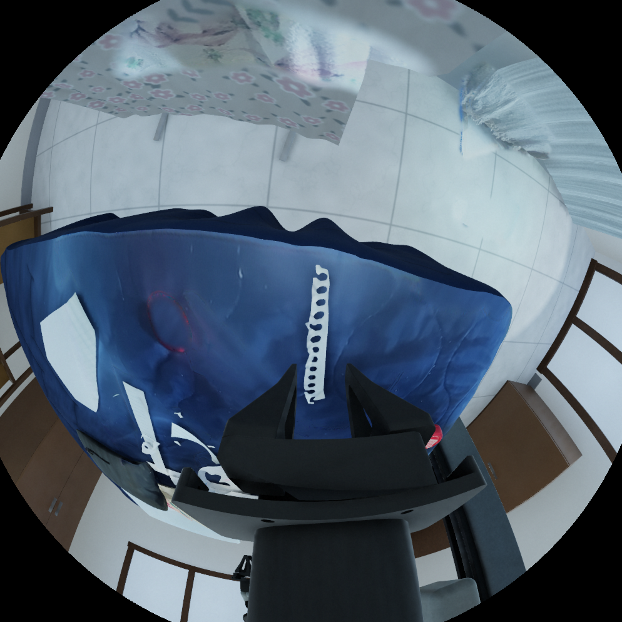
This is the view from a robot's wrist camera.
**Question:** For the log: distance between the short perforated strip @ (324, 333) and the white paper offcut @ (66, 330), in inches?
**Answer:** 11.6in

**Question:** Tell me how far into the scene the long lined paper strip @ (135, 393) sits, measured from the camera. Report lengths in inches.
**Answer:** 8.0in

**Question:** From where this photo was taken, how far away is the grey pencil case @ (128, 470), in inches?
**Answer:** 10.9in

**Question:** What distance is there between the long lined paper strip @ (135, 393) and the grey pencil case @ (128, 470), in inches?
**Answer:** 10.4in

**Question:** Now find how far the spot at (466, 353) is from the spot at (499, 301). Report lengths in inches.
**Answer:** 2.3in

